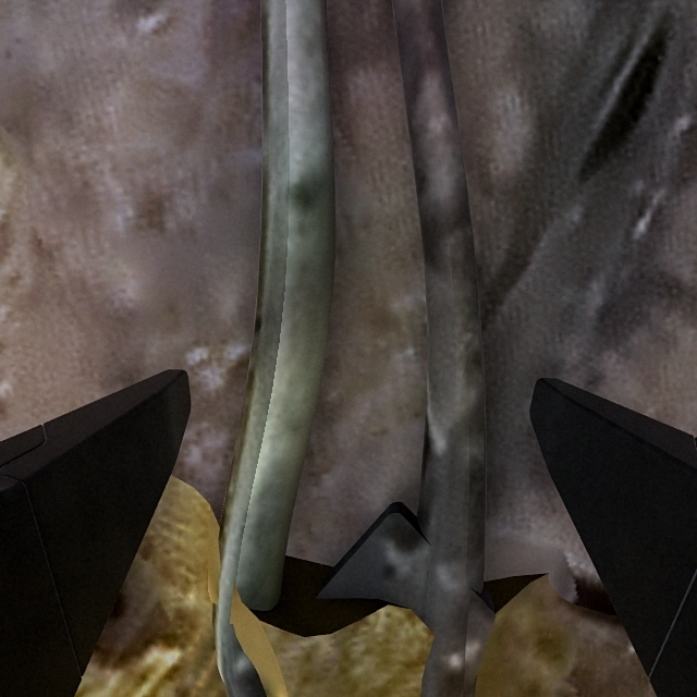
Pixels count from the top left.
Tool tip up/down in camera frame to the surface at (x=463, y=254) = up
range to the surface at (x=21, y=237) from gripper tips (mm) = 92
gripper approach offset of the surface at (x=463, y=254) (mm) = 11
left/right shift for the surface at (x=312, y=15) (mm) = left by 11
the surface at (x=463, y=254) L/R of the jaws = right
jaw tips to the surface at (x=312, y=15) forward along the gripper's axis (mm) = 23
